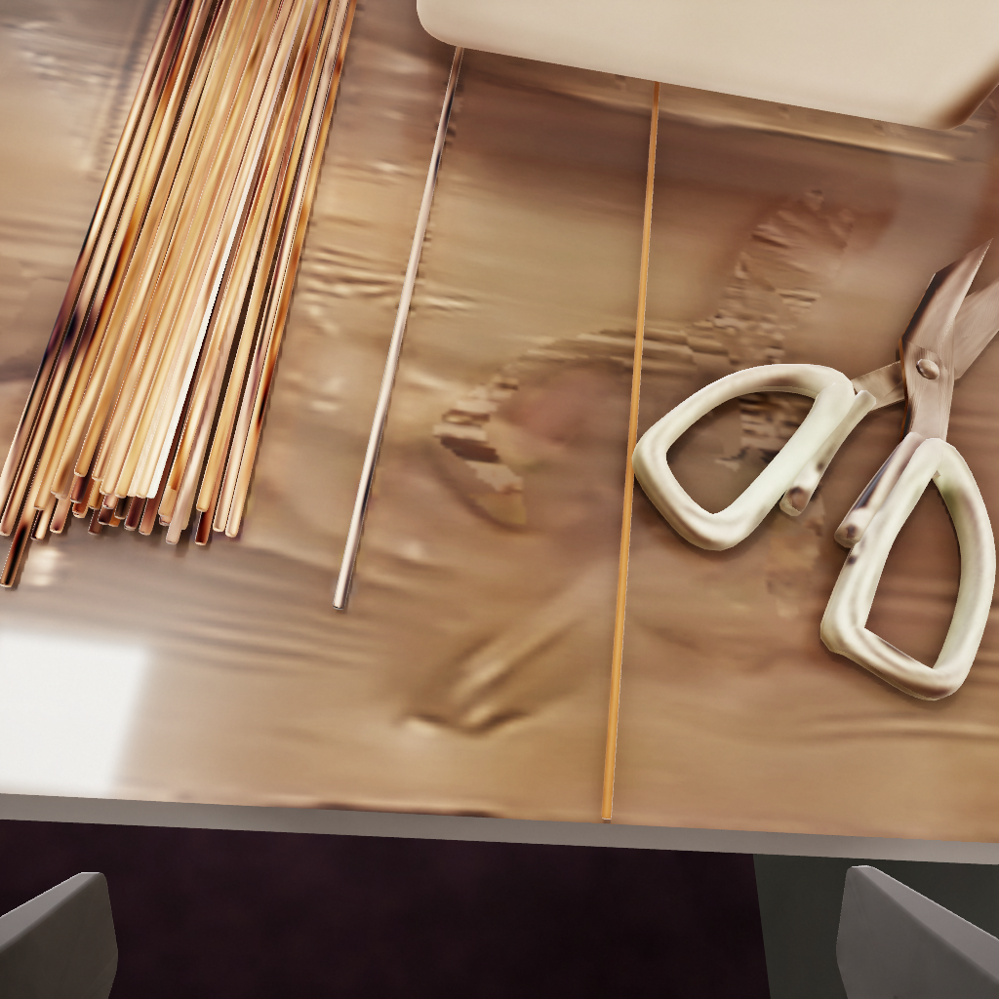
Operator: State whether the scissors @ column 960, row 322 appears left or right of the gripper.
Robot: right
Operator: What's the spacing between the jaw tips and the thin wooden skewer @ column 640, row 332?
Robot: 19.0 centimeters
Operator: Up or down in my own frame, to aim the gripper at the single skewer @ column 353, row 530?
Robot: up
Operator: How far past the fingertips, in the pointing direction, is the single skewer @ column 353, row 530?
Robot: 11.4 centimeters
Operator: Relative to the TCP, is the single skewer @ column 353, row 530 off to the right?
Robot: no
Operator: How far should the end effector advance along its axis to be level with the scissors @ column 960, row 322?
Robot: 20.8 centimeters
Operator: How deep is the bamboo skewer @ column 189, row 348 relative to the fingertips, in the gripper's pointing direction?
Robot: 13.3 centimeters
